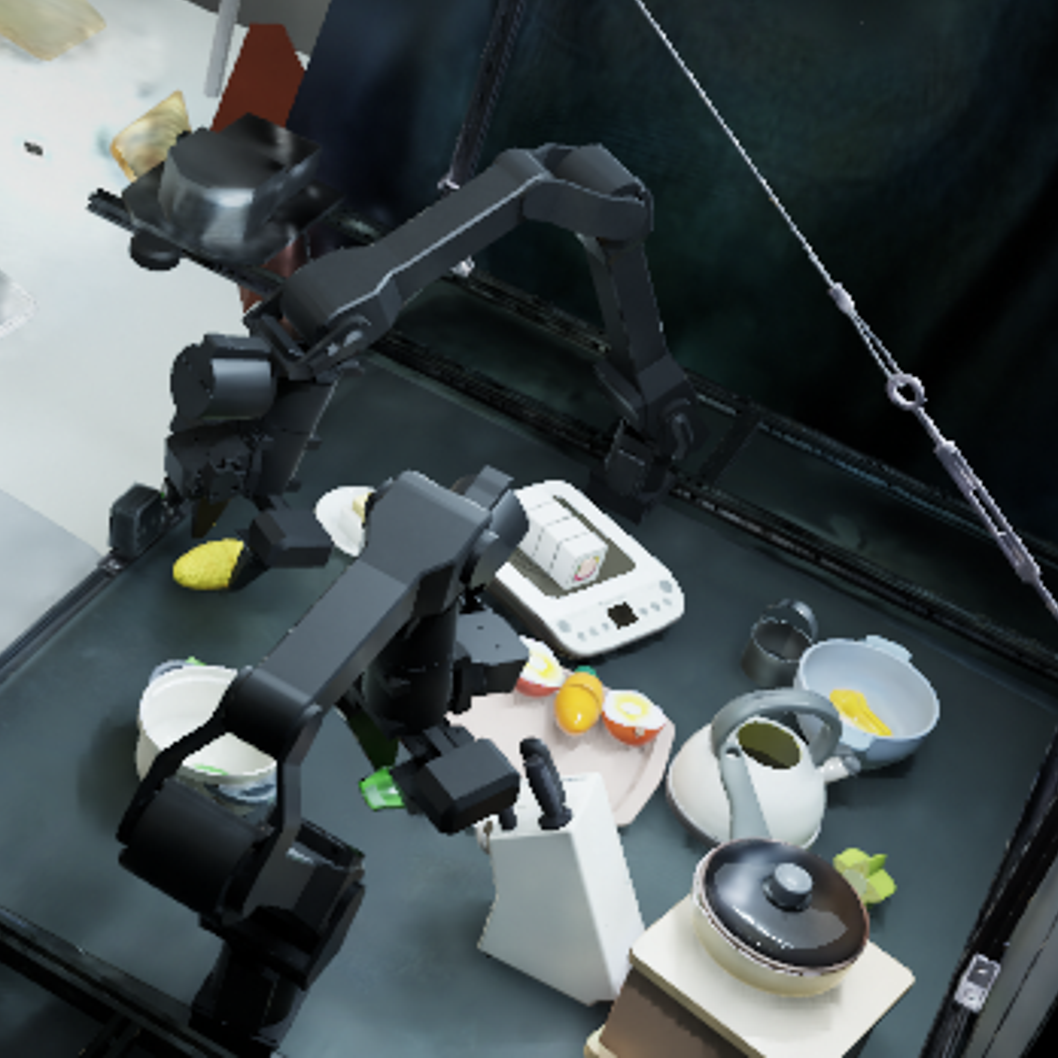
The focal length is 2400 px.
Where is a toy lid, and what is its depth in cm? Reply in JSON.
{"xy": [740, 898], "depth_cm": 160.0}
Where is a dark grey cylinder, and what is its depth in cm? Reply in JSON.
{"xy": [764, 670], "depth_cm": 203.0}
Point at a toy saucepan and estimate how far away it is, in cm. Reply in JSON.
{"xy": [731, 956], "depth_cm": 158.3}
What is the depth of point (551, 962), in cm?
169.3
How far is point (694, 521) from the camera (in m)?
2.212
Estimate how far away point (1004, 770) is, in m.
2.021
